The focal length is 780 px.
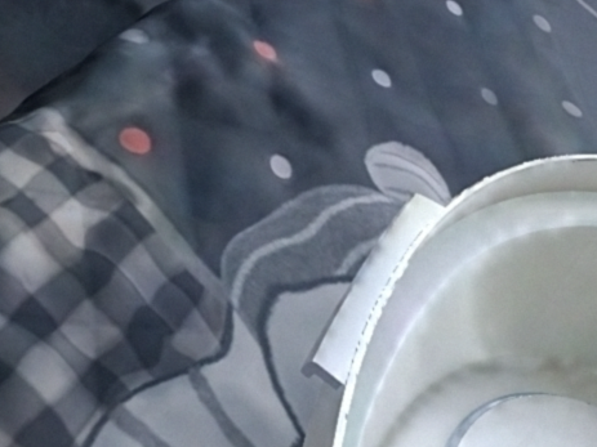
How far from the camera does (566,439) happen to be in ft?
0.615

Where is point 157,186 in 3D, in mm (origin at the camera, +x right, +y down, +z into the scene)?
(-38, -10, 208)

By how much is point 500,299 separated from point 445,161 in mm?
100

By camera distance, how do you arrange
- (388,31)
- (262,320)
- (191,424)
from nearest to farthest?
(191,424)
(262,320)
(388,31)

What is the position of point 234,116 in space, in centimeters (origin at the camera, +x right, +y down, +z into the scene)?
(-2.0, -3.1, 23.7)

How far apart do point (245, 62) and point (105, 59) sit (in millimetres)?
48

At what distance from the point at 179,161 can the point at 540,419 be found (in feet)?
0.375

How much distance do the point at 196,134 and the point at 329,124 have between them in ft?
0.149

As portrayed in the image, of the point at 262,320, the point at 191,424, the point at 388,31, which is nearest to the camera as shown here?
the point at 191,424

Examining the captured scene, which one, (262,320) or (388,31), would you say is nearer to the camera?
(262,320)

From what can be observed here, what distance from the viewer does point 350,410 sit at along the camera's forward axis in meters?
0.112

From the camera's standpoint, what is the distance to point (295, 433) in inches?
7.20

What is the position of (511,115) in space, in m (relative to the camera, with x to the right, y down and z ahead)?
(0.077, -0.039, 0.312)

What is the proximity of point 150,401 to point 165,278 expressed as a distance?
3.4 centimetres

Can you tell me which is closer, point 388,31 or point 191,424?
point 191,424

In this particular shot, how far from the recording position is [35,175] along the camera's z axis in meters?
0.188

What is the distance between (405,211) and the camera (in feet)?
0.438

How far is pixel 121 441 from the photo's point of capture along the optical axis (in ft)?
0.519

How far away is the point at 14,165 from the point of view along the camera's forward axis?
186 mm

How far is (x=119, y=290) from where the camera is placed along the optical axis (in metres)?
0.182

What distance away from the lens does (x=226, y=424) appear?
0.567ft

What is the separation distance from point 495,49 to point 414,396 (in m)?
0.201
